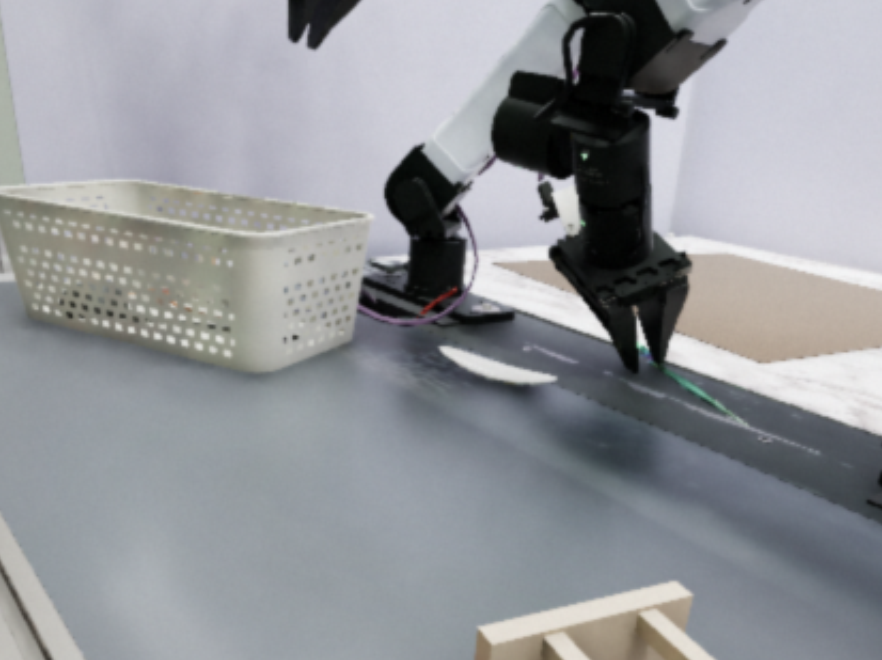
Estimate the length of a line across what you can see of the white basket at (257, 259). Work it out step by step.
Physical size: about 31.0 cm
Opposite edges: (6, 249), (358, 299)
Size in the image = sqrt((358 - 6)^2 + (299 - 249)^2) = 356 px
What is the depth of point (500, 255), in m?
1.18
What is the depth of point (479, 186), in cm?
123.7
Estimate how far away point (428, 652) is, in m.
0.33
